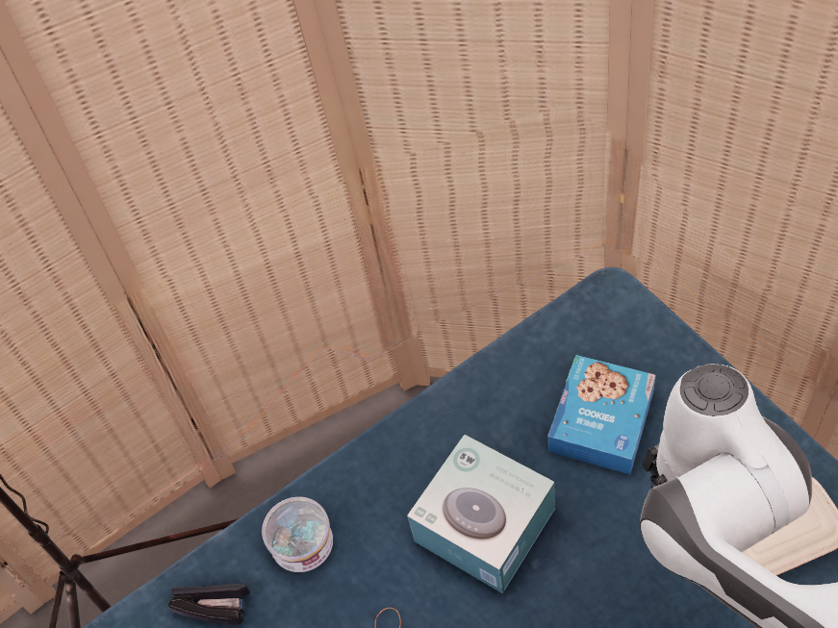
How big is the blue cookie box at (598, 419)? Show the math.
Actual size ~ 16.9 cm
Edge pixels: (587, 462), (614, 364)
Size in pixels = sqrt((614 - 587)**2 + (462 - 364)**2) = 102 px
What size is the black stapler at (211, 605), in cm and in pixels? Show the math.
Actual size ~ 11.1 cm
Edge pixels: (170, 608), (244, 603)
Size in pixels = sqrt((244 - 170)**2 + (608 - 603)**2) = 74 px
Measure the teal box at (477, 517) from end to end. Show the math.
Actual size ~ 18.2 cm
Edge pixels: (451, 562), (512, 459)
Size in pixels = sqrt((512 - 451)**2 + (562 - 459)**2) = 120 px
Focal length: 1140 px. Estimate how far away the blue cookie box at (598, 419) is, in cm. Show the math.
Distance = focal length * actual size / size in pixels = 1140 * 16.9 / 102 = 188.9 cm
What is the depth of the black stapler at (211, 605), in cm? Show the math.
Distance = focal length * actual size / size in pixels = 1140 * 11.1 / 74 = 171.0 cm
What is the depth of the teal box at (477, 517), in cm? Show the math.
Distance = focal length * actual size / size in pixels = 1140 * 18.2 / 120 = 172.9 cm
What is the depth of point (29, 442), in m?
2.14
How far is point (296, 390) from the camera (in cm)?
254.9
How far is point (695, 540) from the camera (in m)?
1.10
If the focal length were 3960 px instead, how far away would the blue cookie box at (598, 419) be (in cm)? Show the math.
Distance = focal length * actual size / size in pixels = 3960 * 16.9 / 102 = 656.1 cm
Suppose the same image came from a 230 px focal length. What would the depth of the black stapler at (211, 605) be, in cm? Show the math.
Distance = focal length * actual size / size in pixels = 230 * 11.1 / 74 = 34.5 cm
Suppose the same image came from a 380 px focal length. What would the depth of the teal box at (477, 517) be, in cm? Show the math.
Distance = focal length * actual size / size in pixels = 380 * 18.2 / 120 = 57.6 cm
